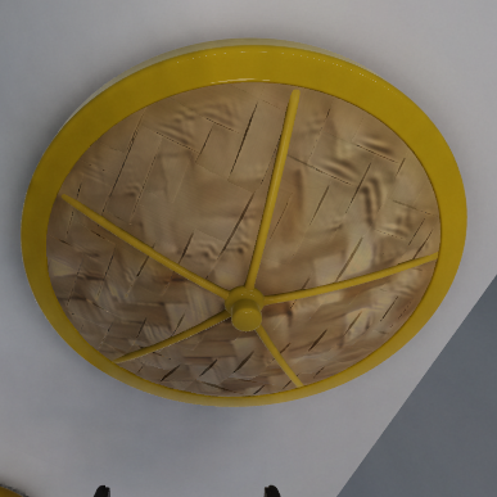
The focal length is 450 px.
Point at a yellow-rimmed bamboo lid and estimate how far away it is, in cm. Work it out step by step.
Position in the image: (157, 236)
Edges: (20, 222), (467, 222)
Apparent size = 467 - 20 = 447 px
Physical size: about 20.9 cm
Distance = focal length * physical size / apparent size = 450 * 20.9 / 447 = 21.0 cm
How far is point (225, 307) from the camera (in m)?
0.207
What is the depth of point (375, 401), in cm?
30.4
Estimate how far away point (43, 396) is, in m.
0.305
